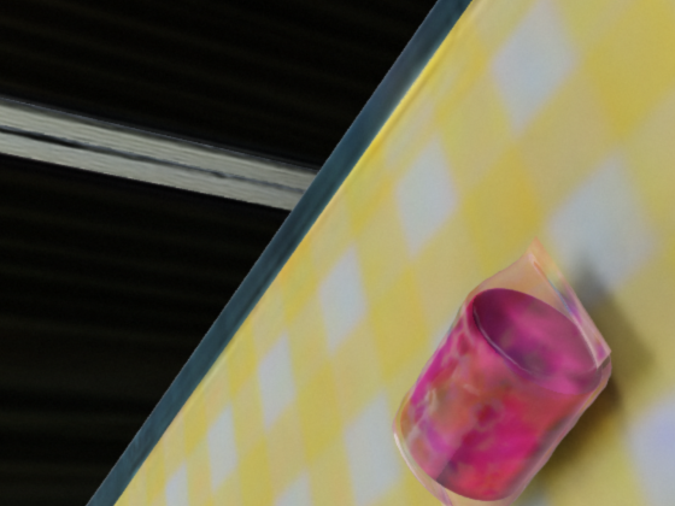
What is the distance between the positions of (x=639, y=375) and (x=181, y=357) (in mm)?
824

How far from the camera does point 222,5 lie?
0.846 meters

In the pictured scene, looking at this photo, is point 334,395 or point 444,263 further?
point 334,395

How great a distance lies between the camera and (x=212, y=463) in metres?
0.393

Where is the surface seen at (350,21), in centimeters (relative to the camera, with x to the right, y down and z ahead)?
(1.2, -21.3, 88.4)

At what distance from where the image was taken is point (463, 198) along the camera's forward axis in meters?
0.260

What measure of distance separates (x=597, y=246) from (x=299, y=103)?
0.754 meters

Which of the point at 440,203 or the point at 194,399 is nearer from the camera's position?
the point at 440,203

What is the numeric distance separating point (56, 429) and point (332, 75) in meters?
0.433

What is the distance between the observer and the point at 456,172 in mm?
265

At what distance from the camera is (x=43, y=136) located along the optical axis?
35.21 inches

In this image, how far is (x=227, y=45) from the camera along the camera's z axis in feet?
2.880

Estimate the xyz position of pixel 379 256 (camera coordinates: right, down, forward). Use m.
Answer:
(0.013, 0.001, 0.296)

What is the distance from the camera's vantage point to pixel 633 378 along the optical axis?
7.63 inches

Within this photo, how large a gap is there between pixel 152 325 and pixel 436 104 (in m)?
0.729

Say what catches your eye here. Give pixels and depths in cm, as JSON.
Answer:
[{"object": "pink wrapped candy", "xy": [469, 448], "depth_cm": 19.5}]

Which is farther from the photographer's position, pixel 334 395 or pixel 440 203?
pixel 334 395

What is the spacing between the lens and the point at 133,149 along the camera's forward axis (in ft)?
3.047
